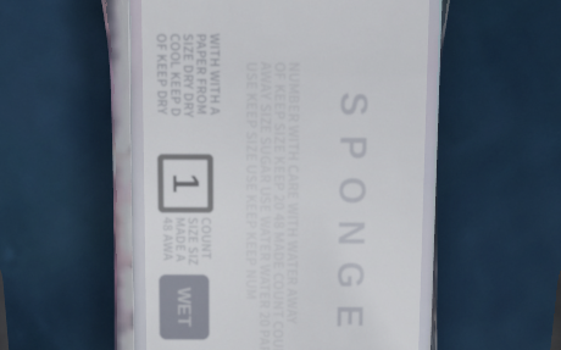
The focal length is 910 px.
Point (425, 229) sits 20.6cm from the camera.
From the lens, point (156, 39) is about 19.8cm away.
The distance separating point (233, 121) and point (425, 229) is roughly 4.9cm.
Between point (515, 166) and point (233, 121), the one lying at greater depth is point (515, 166).
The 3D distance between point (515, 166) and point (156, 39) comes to 9.9cm.
